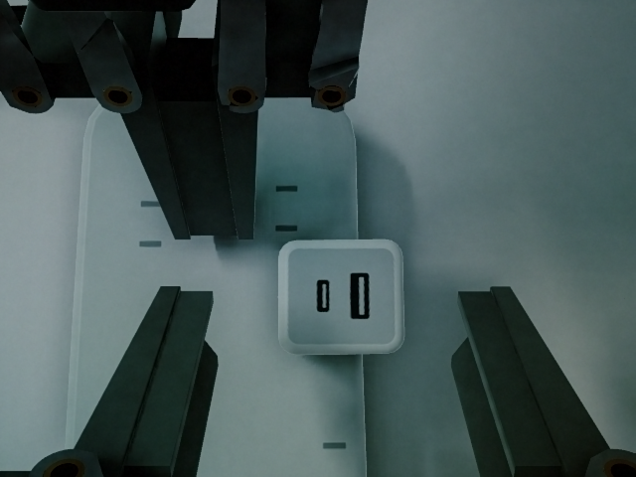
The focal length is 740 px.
Looking at this photo, what's the depth of the white charger seen at (322, 305)? -> Around 20.2 cm.
From the camera's point of view, which is nearer: the spot at pixel (175, 18) or the spot at pixel (469, 310)? -> The closer one is the spot at pixel (469, 310).
Judging by depth only, is the spot at pixel (95, 79) nearer to the viewer than the spot at pixel (211, 192)? Yes or no? -> yes
distance the spot at pixel (175, 18) and the spot at pixel (252, 185) -> It's about 7.1 cm.
Can you tell how far the spot at pixel (252, 185) is from the camera? -> Maybe 19.3 cm.
